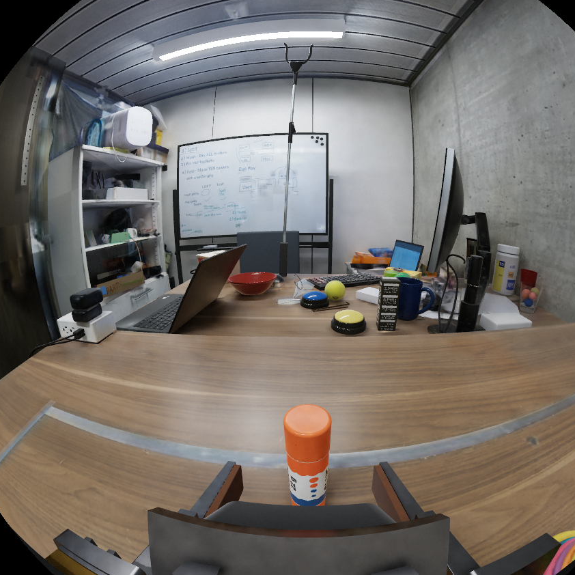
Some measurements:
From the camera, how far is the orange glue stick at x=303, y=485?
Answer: About 5.2 inches.
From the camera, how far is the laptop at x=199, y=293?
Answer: About 24.9 inches.
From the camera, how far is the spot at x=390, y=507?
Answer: About 2.6 inches.
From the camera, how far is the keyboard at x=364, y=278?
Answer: About 39.9 inches.
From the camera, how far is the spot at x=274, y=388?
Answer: About 12.4 inches.
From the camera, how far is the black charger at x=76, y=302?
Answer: About 15.9 inches.
